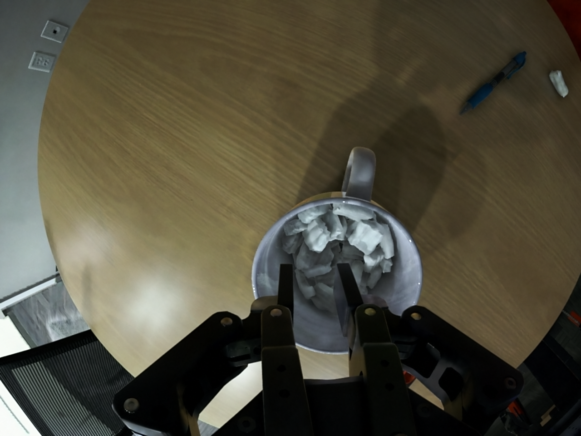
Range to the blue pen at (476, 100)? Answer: 19.4 cm.
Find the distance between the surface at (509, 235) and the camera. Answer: 22.1 cm.
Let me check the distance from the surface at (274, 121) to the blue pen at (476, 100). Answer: 20.5 cm.
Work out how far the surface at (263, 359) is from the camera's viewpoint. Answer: 7.2 cm.
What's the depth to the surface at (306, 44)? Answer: 22.4 cm.
